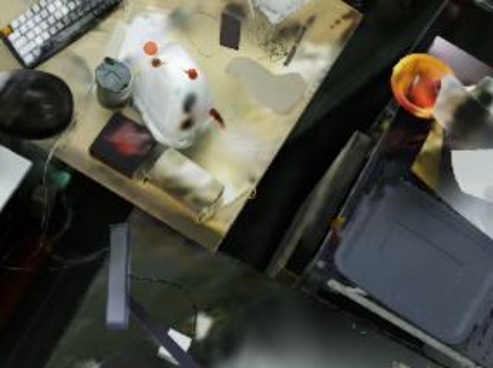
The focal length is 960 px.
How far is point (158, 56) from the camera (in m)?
2.162
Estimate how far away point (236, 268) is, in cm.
223.1
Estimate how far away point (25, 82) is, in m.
2.181
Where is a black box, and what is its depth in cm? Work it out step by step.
Location: (118, 140)
Opposite edges: (108, 167), (138, 123)
Span in pixels = sqrt((138 - 108)**2 + (167 - 123)**2) = 53 px
Physical span ~ 12.2 cm
Depth = focal length * physical span / span in pixels = 960 * 12.2 / 53 = 221.0 cm
